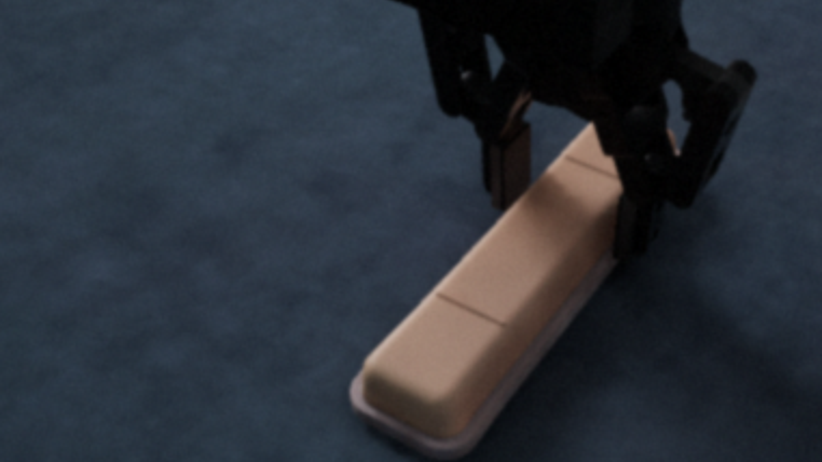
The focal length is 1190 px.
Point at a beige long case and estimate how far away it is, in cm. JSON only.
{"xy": [473, 350], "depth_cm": 44.1}
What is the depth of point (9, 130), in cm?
55.8
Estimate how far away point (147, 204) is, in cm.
52.5
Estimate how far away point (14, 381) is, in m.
0.451
